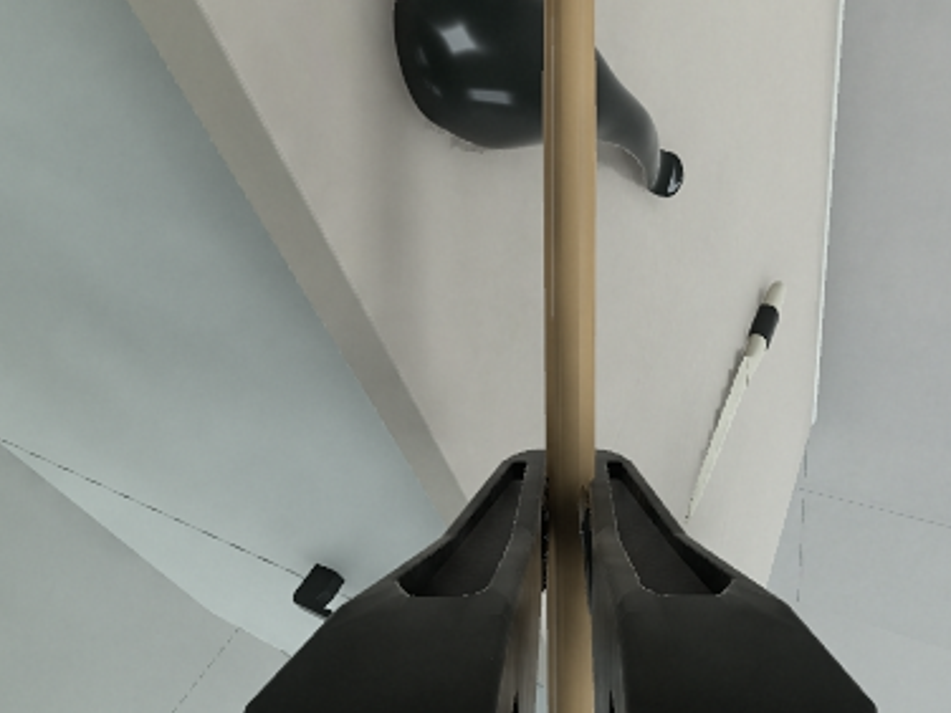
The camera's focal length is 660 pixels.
What left-right shift would put the TCP in line with the white knife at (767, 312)? -> Right 0.142 metres.
How far forward must the end effector still travel before its fingertips draw even with the white knife? -> 0.358 metres.
